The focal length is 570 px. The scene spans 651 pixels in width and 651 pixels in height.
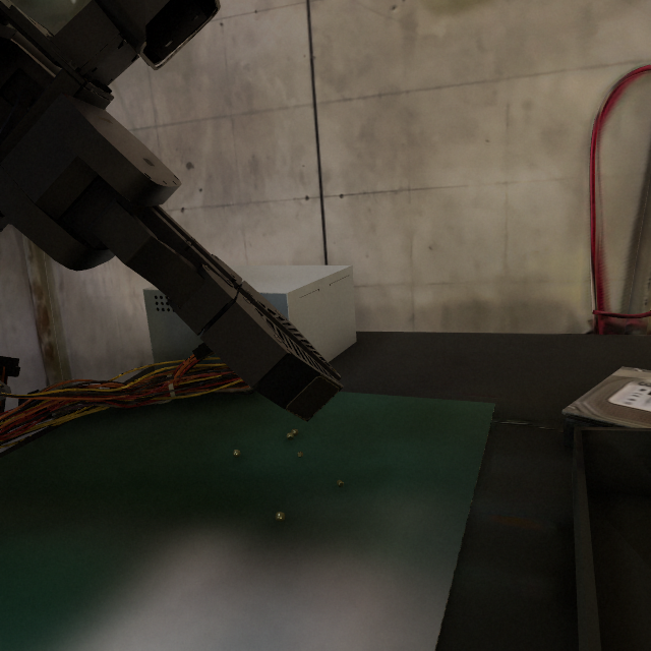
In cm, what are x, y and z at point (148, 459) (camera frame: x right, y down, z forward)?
(-11.1, 8.3, 35.6)

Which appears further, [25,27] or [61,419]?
[61,419]

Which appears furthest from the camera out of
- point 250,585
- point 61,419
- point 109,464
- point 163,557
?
point 61,419

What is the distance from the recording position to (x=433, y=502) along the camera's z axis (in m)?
0.288

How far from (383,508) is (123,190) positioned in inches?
7.61

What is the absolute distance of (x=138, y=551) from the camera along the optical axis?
26.5 centimetres

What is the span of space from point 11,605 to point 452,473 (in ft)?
0.713

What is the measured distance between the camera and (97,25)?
0.255m

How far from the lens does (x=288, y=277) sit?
52.2 cm

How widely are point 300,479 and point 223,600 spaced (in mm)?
96

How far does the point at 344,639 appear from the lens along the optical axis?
0.207 meters

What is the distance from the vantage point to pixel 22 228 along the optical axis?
0.789ft

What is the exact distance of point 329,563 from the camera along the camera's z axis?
24.8 centimetres

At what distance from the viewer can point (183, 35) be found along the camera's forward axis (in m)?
0.295

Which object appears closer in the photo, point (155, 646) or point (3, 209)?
point (155, 646)

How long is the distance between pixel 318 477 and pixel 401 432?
0.073 m

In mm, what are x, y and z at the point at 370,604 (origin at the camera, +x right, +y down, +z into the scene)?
(18, 109, 222)
